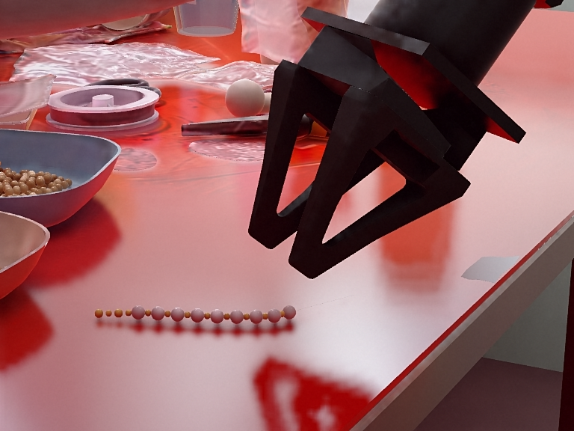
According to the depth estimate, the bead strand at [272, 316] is 569 mm from the camera.
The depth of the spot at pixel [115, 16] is 231 mm.
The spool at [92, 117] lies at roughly 894 mm from the camera.
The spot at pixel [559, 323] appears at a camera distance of 2293 mm.
